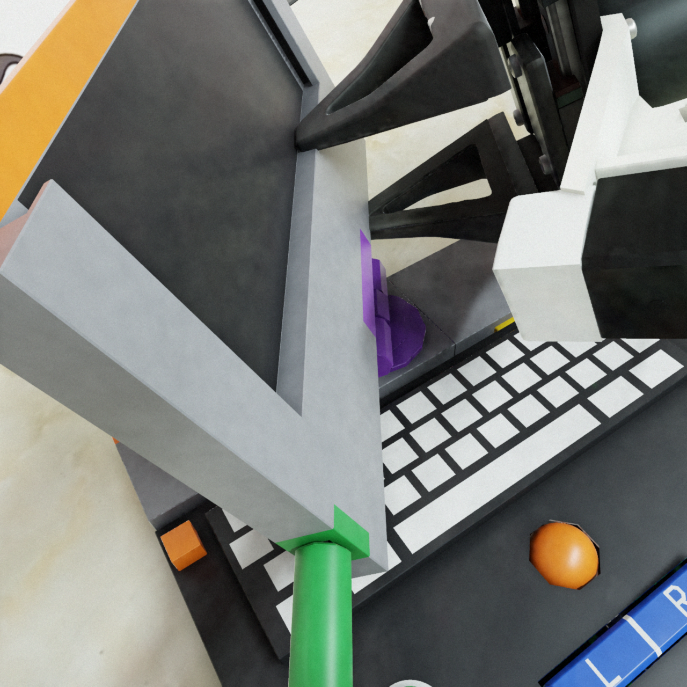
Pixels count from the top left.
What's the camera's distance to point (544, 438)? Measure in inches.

7.9 inches.

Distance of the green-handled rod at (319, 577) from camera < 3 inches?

No.

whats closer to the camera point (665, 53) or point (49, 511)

Point (665, 53).

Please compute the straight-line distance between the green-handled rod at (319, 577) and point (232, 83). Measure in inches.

5.7 inches.

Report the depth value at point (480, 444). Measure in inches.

8.0 inches.

